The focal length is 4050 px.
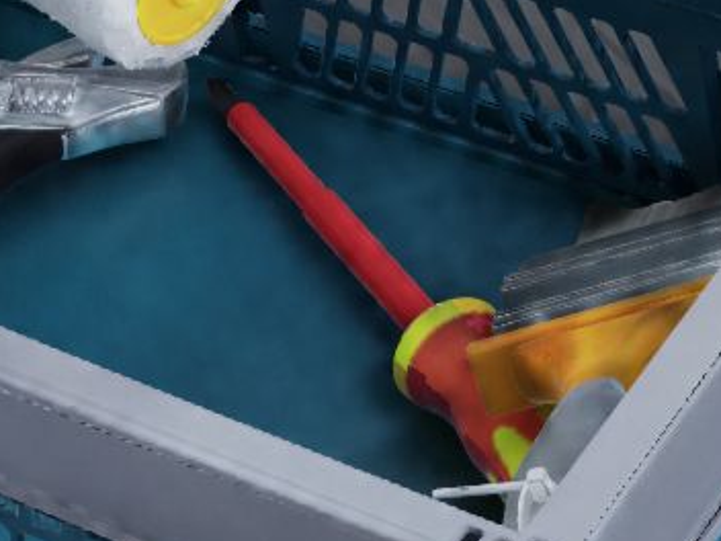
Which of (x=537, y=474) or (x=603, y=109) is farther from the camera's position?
(x=603, y=109)

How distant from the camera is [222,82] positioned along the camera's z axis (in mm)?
858

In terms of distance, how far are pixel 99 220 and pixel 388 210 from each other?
6.2 centimetres

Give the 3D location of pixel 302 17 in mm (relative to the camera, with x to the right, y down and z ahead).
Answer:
(-12, -53, 844)

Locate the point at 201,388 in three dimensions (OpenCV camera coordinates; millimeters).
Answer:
(-32, 24, 811)

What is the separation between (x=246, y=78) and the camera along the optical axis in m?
0.869

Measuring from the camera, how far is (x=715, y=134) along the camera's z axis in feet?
2.605

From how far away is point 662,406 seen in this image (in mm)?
589

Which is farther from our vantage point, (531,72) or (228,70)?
(228,70)

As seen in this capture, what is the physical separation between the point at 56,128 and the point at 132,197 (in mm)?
23

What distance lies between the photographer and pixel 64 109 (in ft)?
2.790

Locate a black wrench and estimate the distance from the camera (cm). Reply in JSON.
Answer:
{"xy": [99, 111], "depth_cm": 84.8}

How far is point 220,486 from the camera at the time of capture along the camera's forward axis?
59.9cm

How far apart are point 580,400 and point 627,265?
0.062 meters

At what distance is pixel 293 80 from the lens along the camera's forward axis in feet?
2.827

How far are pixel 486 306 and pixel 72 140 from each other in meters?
0.107

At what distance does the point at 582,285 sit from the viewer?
0.756 m
